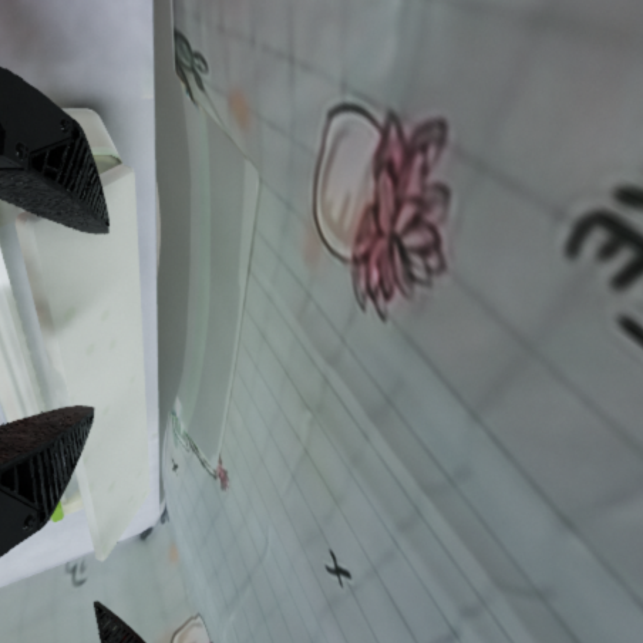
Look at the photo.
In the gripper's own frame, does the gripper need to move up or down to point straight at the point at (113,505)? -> down
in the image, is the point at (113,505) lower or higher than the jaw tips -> lower
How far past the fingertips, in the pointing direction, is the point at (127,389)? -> roughly 10.3 centimeters
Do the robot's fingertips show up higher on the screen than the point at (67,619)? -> yes
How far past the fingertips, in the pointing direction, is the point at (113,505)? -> roughly 15.6 centimeters
